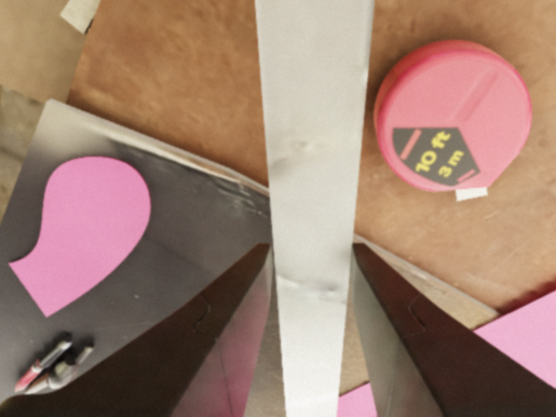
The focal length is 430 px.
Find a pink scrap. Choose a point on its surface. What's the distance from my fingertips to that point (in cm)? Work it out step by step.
Where the fingertips would meet: pixel (316, 251), depth ≈ 13.5 cm
Pink scrap: pixel (105, 220), depth ≈ 19.9 cm
Forward = object depth − fingertip depth = 19.9 − 13.5 = 6.4 cm
Right of the fingertips ≈ -9.7 cm
Down from the fingertips ≈ -0.6 cm
Straight-line distance = √(forward² + right² + down²) = √(6.4² + (-9.7)² + (-0.6)²) = 11.6 cm
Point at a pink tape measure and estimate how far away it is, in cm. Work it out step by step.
Position in the image: (436, 144)
Edges: (403, 180), (497, 54)
Size in the image = √((497 − 403)² + (180 − 54)²) = 157 px
Actual size ≈ 5.5 cm
Distance = focal length × actual size / size in the image = 430 × 5.5 / 157 = 15.1 cm
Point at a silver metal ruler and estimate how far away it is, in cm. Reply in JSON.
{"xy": [324, 145], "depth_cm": 10.9}
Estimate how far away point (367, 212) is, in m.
0.202
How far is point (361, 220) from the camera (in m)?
0.205
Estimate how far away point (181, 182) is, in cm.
18.9
